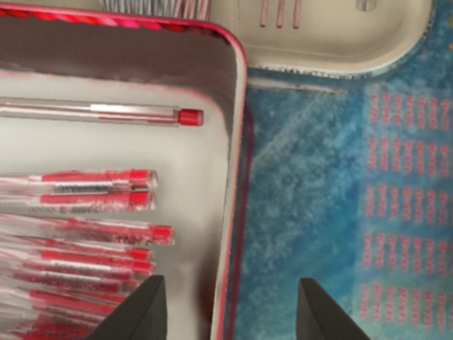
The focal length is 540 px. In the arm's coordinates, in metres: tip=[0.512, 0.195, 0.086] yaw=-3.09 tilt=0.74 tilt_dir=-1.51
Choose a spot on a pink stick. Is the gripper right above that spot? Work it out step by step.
Pink stick: pixel (279, 26)
Going straight down, the gripper lands at: (236, 302)
Error right in the image ≈ 0.019 m
Error up in the image ≈ 0.129 m
Image right, in the arm's axes = (cos(yaw), sin(yaw)) = (cos(-3.09), sin(-3.09)) = (-0.999, -0.052)
Image up, in the arm's axes = (-sin(yaw), cos(yaw)) = (0.052, -0.999)
Move = error right × image right + error up × image up = 0.019 × (-0.999, -0.052) + 0.129 × (0.052, -0.999) = (-0.012, -0.130) m
New position = tip + move = (0.512, 0.195) + (-0.012, -0.130) = (0.500, 0.065) m
Length of the move = √((-0.012)² + (-0.130)²) = 0.131 m
Lined up (within 0.02 m)? 0.131 ≥ 0.02, so no
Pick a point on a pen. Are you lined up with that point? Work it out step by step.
Pen: pixel (62, 205)
Going straight down, the gripper lands at: (236, 302)
Error right in the image ≈ -0.076 m
Error up in the image ≈ 0.039 m
Image right, in the arm's axes = (cos(yaw), sin(yaw)) = (cos(-3.09), sin(-3.09)) = (-0.999, -0.052)
Image up, in the arm's axes = (-sin(yaw), cos(yaw)) = (0.052, -0.999)
Move = error right × image right + error up × image up = -0.076 × (-0.999, -0.052) + 0.039 × (0.052, -0.999) = (0.078, -0.035) m
New position = tip + move = (0.512, 0.195) + (0.078, -0.035) = (0.590, 0.160) m
Length of the move = √(0.078² + (-0.035)²) = 0.085 m
Lined up (within 0.02 m)? 0.085 ≥ 0.02, so no
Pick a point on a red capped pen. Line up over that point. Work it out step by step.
Red capped pen: pixel (84, 113)
Going straight down, the gripper lands at: (236, 302)
Error right in the image ≈ -0.071 m
Error up in the image ≈ 0.082 m
Image right, in the arm's axes = (cos(yaw), sin(yaw)) = (cos(-3.09), sin(-3.09)) = (-0.999, -0.052)
Image up, in the arm's axes = (-sin(yaw), cos(yaw)) = (0.052, -0.999)
Move = error right × image right + error up × image up = -0.071 × (-0.999, -0.052) + 0.082 × (0.052, -0.999) = (0.075, -0.078) m
New position = tip + move = (0.512, 0.195) + (0.075, -0.078) = (0.587, 0.117) m
Length of the move = √(0.075² + (-0.078)²) = 0.108 m
Lined up to begin with (within 0.02 m)? 0.108 ≥ 0.02, so no
